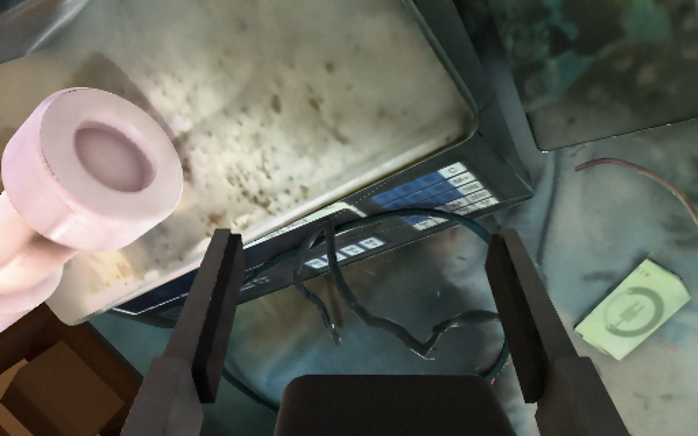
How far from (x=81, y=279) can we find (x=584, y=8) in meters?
0.341

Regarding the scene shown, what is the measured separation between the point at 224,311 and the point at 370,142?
0.442ft

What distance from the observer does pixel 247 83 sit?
0.819 feet

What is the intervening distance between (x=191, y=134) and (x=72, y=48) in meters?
0.079

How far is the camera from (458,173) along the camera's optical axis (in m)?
0.281

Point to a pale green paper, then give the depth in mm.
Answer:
(607, 330), 339 mm

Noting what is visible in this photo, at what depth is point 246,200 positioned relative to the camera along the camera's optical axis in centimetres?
27.8

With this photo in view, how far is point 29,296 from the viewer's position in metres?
0.313

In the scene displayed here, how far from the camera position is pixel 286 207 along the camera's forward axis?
27.0cm

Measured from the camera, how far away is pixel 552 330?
115 mm

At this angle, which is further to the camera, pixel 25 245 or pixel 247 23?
pixel 25 245

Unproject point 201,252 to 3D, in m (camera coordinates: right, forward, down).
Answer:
(-0.086, 0.305, 0.020)

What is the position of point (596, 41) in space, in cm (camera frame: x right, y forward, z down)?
(11.9, 25.2, -8.5)

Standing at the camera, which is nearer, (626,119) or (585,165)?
(626,119)

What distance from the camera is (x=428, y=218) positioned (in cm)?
32.6

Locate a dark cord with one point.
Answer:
[379, 215]

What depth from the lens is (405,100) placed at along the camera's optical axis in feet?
0.741

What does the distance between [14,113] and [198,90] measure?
135mm

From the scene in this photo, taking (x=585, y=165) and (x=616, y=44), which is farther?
(x=585, y=165)
